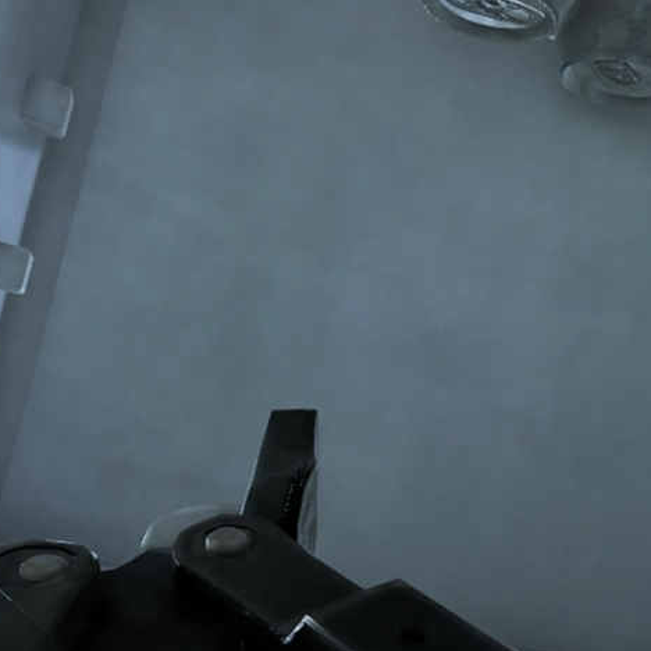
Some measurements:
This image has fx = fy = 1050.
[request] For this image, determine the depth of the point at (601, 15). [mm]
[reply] 429
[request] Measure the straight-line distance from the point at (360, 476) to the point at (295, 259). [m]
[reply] 0.10
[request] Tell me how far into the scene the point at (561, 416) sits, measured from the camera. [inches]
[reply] 19
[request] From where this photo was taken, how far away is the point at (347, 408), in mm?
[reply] 463
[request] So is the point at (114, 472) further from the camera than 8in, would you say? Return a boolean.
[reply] true
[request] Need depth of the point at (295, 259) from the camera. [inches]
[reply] 18
